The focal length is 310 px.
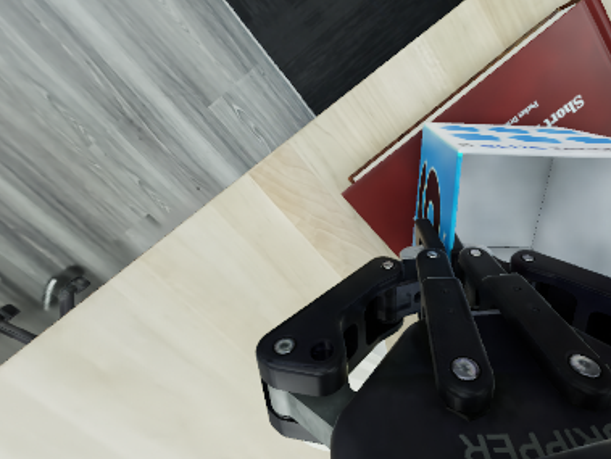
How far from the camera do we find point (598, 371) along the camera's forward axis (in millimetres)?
56

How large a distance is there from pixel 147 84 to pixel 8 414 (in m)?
0.999

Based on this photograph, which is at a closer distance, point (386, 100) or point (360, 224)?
point (386, 100)

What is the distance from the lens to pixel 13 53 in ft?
3.907

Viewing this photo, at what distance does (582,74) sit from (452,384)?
209mm

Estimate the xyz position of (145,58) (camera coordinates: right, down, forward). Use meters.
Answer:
(-0.477, -0.563, 1.107)

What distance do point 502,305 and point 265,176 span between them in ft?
0.693

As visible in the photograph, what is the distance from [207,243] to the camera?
301 mm

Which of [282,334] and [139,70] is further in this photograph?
[139,70]

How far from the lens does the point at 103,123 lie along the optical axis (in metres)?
1.232

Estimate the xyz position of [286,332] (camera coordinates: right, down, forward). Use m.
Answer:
(-0.002, 0.027, 0.093)

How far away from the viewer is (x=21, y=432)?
44.4 cm

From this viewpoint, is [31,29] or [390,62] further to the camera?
[31,29]

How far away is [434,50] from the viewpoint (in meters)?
0.197

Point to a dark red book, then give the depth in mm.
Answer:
(550, 76), 155 mm

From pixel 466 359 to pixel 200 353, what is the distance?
1.080ft

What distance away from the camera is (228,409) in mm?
385

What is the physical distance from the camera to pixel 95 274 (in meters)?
1.520
